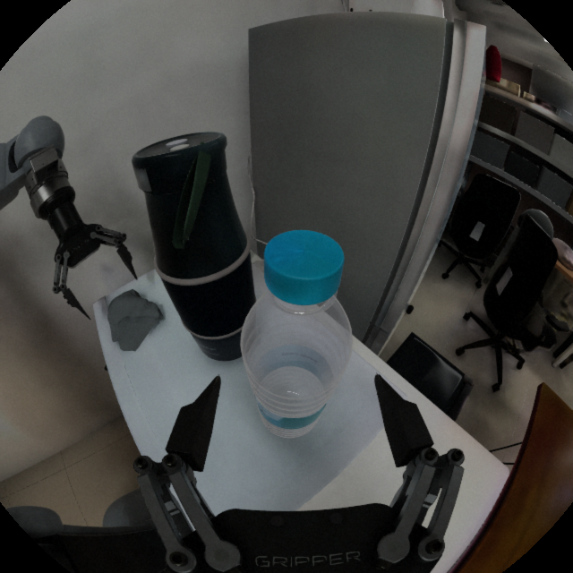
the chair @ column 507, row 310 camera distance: 96.0 cm.
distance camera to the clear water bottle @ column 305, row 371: 11.0 cm.
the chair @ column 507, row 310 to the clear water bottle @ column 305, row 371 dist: 146.4 cm.
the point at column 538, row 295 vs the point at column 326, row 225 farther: The point at column 538, row 295.
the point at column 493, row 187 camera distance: 115.0 cm.
